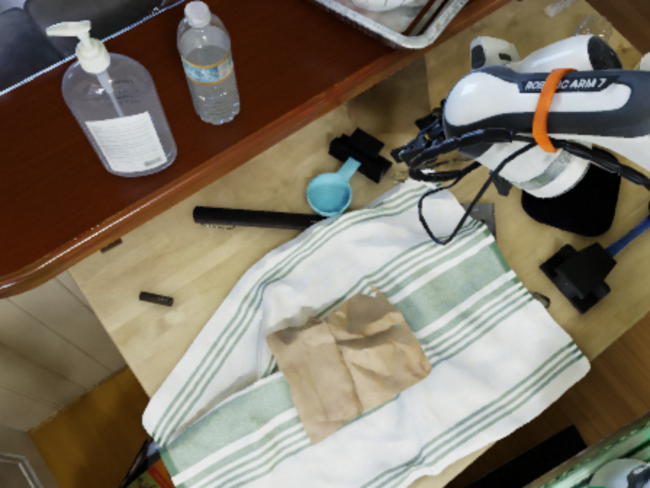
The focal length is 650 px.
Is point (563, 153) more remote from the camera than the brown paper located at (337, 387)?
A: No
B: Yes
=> A
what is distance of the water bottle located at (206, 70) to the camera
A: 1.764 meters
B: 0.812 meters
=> B
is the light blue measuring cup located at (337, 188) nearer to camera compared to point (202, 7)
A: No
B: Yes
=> A
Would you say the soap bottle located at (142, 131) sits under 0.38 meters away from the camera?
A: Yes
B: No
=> B
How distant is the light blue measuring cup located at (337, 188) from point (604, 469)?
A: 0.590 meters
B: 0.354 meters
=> A
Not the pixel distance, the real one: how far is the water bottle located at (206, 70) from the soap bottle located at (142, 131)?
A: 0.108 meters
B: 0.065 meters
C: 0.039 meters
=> A
